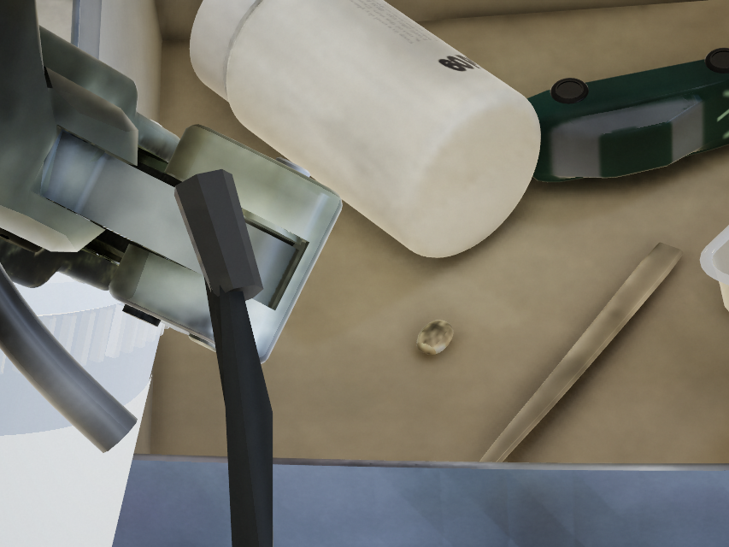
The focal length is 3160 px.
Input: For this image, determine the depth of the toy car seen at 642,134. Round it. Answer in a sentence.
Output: Its depth is about 85 centimetres.
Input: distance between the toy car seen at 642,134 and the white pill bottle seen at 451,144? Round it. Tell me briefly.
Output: roughly 6 centimetres
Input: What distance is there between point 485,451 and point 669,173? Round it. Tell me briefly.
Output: approx 11 centimetres
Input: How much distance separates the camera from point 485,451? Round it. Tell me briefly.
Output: Maybe 80 centimetres.
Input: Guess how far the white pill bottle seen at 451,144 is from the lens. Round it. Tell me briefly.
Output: Depth: 82 centimetres.
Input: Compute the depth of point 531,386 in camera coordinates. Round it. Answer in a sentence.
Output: I'd say 81 centimetres.
